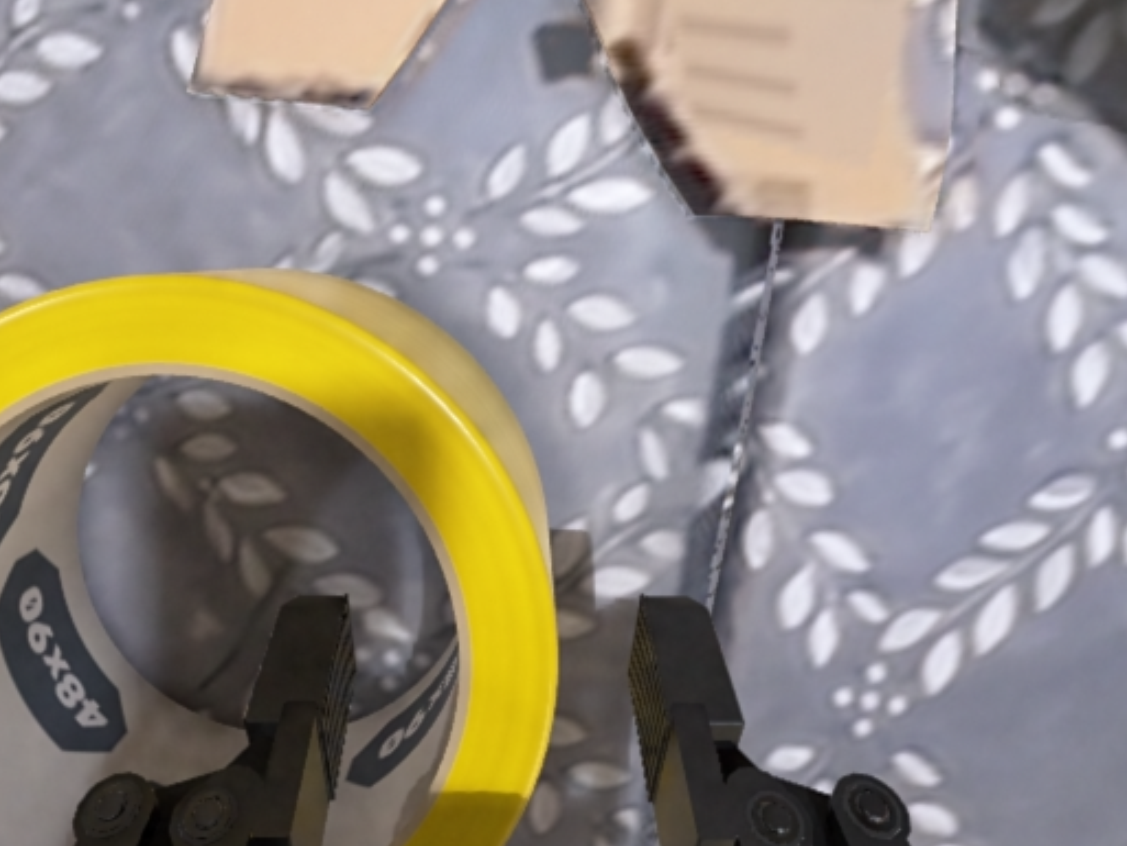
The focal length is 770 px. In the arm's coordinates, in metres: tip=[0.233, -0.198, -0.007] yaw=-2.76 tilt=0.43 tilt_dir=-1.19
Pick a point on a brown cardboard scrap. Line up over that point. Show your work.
Brown cardboard scrap: at (778, 93)
Where the gripper would land: (494, 517)
Offset right in the picture ≈ 0.052 m
Offset up in the picture ≈ 0.081 m
Picture right, in the arm's axes = (cos(yaw), sin(yaw)) = (cos(-2.76), sin(-2.76)) = (-0.928, -0.372)
Picture up, in the arm's axes = (-sin(yaw), cos(yaw)) = (0.372, -0.928)
Move = offset right × picture right + offset up × picture up = 0.052 × (-0.928, -0.372) + 0.081 × (0.372, -0.928) = (-0.018, -0.095) m
Target = tip + move = (0.233, -0.198) + (-0.018, -0.095) = (0.215, -0.293) m
Length of the move = √((-0.018)² + (-0.095)²) = 0.097 m
Lined up before the move (within 0.02 m)? 0.097 ≥ 0.02, so no
